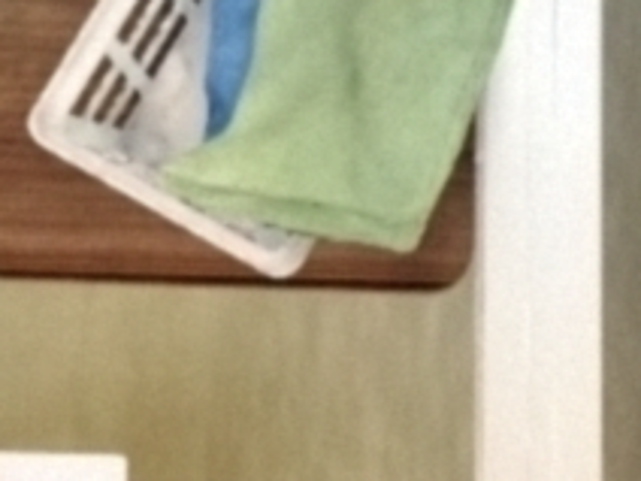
1. Using depth, how far is the green hand towel at pixel (370, 98) from the white basket at pixel (155, 137)?
a) 50.2 cm
b) 10.2 cm
c) 29.5 cm
d) 17.4 cm
b
2. Please determine how far apart the spot at pixel (482, 31) and the spot at pixel (43, 80) are.
a) 23.6 cm
b) 11.8 cm
c) 16.7 cm
d) 33.5 cm
c
3. At what distance from the camera does the spot at pixel (92, 140) appear?
a) 90.7 cm
b) 190.2 cm
a
4. Estimate how far from the lens the white basket at pixel (155, 137) is.
a) 186.8 cm
b) 93.7 cm
b
5. The spot at pixel (43, 80): more than 52 cm from the lens or not?
a) No
b) Yes
b
6. Can you tell how far the green hand towel at pixel (370, 98) is from the camera?
a) 48.9 cm
b) 86.6 cm
b
7. How far is the spot at pixel (482, 31) from me, looking through this camera?
a) 8.2 cm
b) 86.6 cm
c) 18.0 cm
d) 39.5 cm
b
